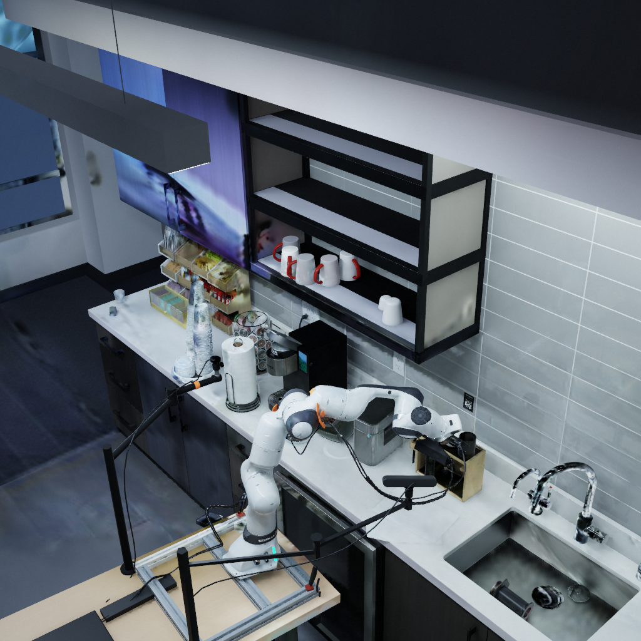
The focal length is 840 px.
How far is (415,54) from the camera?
2059 millimetres

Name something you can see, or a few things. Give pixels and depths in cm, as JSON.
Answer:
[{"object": "paper towel roll", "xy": [239, 368], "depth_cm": 373.7}, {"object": "white mug", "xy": [328, 273], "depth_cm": 349.0}, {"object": "tea box", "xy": [171, 304], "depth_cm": 456.6}]

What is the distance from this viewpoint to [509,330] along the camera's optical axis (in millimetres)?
3132

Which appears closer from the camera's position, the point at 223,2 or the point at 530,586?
the point at 223,2

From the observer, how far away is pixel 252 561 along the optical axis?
10.200 ft

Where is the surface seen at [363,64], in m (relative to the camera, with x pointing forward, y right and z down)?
(2.211, 0.113, -0.673)

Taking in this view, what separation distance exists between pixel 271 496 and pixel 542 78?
173.0 cm

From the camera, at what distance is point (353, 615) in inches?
135.66

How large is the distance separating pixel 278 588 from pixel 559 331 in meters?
1.390

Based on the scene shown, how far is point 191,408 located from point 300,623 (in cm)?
140.5

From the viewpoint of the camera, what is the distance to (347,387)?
13.165ft

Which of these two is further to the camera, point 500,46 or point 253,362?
point 253,362

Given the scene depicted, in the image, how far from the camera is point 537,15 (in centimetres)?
176.2

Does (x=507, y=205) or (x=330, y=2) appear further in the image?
(x=507, y=205)

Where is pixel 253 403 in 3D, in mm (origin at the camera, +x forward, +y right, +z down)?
(3865, -307, 381)

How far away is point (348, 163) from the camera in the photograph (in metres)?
2.995

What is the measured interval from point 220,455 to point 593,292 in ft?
6.654

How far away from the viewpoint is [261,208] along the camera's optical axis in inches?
138.73
